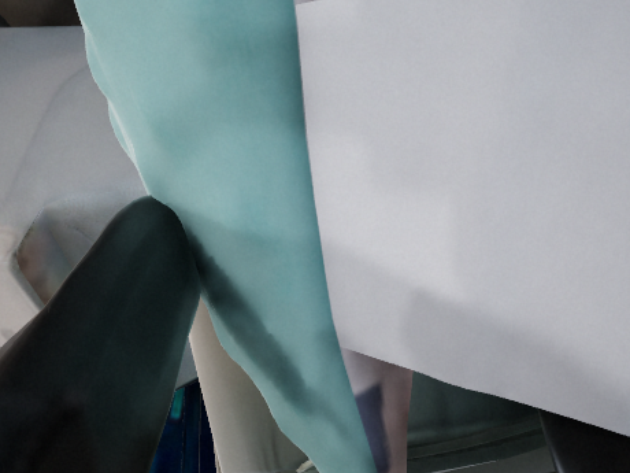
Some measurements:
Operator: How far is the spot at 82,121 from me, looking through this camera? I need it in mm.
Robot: That's 568 mm.
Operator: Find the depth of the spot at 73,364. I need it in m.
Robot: Close to 0.058 m.
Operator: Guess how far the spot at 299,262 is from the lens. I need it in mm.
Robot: 78 mm or so.
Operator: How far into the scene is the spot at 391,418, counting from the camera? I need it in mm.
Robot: I'd estimate 87 mm.
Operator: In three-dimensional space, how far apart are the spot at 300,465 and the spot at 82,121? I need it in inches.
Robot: Close to 17.0 in.
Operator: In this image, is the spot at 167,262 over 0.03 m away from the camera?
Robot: Yes
